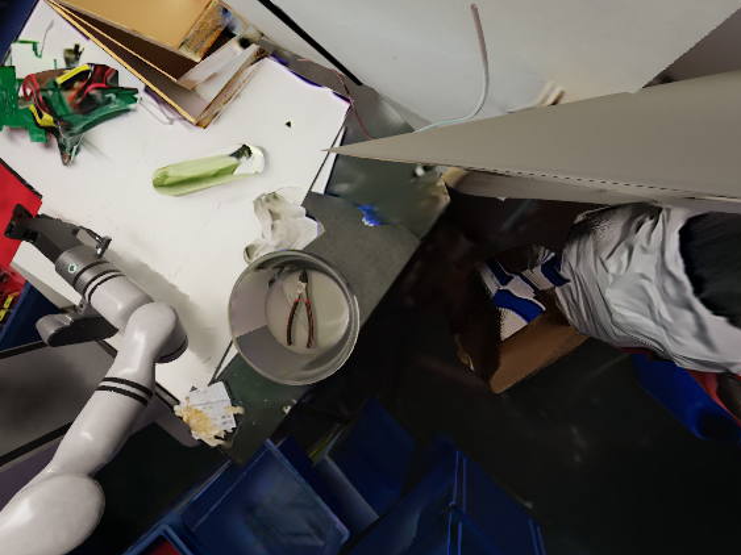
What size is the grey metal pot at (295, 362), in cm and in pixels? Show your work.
True size ≈ 19.8 cm
Opposite edges: (293, 248), (293, 385)
Apparent size = 385 - 248 = 137 px
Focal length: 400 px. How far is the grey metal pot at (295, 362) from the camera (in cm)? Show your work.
Distance from the camera = focal length × true size / apparent size = 400 × 19.8 / 137 = 57.8 cm
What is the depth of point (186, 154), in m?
0.65
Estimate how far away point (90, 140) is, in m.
0.67
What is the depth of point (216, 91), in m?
0.63
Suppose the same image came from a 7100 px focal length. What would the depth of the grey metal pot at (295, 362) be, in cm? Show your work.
Distance from the camera = focal length × true size / apparent size = 7100 × 19.8 / 137 = 1026.1 cm
